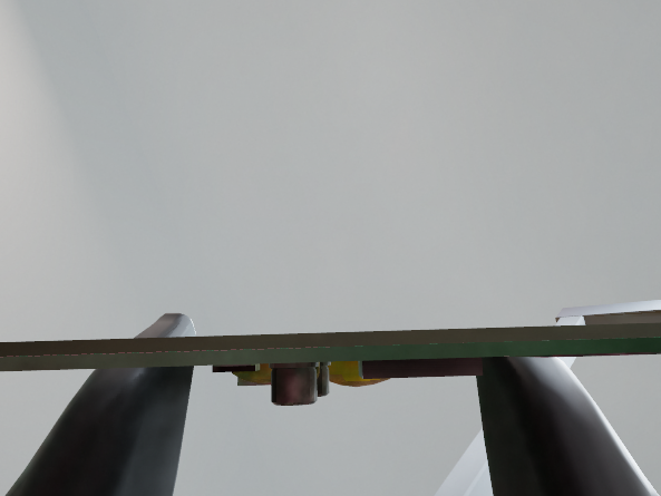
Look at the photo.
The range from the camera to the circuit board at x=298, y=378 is 8.6 cm.
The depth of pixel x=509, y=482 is 8.2 cm.
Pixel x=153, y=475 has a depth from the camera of 8.2 cm.
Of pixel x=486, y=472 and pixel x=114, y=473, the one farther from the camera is pixel x=486, y=472.
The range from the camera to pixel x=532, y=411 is 7.6 cm.
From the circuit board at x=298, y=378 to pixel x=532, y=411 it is 3.1 cm.
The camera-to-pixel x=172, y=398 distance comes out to 9.0 cm.
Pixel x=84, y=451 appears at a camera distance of 7.0 cm.
